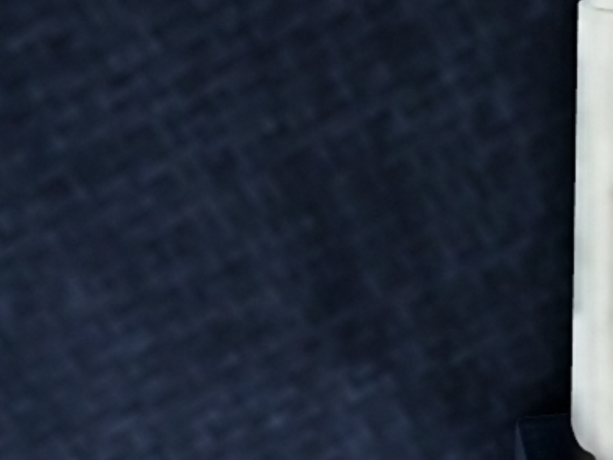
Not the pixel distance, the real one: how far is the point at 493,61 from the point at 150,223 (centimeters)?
I'd say 4.4 centimeters.

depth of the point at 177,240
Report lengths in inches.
About 6.5 inches from the camera.

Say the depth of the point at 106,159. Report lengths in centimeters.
Roughly 16.2 centimeters.

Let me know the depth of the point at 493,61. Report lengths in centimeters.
It's about 15.7 centimeters away.

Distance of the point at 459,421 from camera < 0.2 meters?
yes

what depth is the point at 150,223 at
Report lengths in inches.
Somewhere near 6.4 inches.

